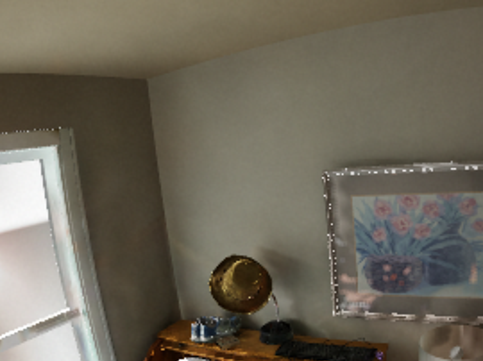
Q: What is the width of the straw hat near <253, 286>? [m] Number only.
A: 0.29
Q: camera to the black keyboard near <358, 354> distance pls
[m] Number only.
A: 1.71
